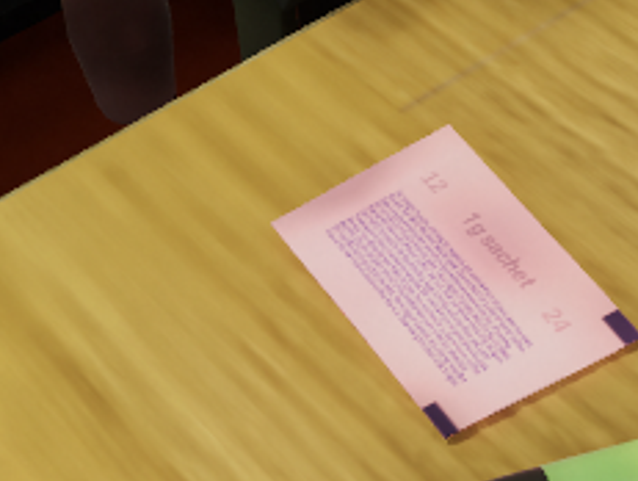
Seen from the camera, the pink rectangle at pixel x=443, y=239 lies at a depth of 29 centimetres.
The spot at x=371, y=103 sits 32 centimetres from the camera.
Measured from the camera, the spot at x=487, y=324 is 28 centimetres away.
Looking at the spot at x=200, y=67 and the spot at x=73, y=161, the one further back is the spot at x=200, y=67.
